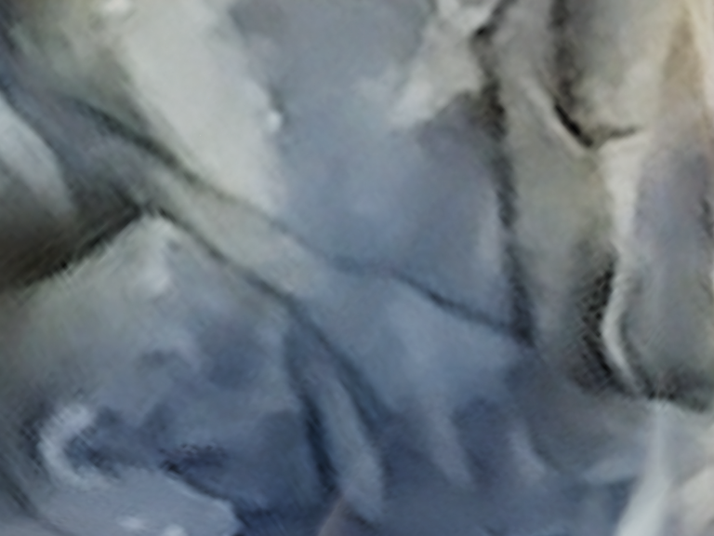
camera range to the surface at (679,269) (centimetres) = 14.4
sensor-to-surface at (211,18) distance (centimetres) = 13.9
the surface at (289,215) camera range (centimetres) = 13.7
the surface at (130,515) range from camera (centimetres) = 14.3
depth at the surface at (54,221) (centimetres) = 13.4
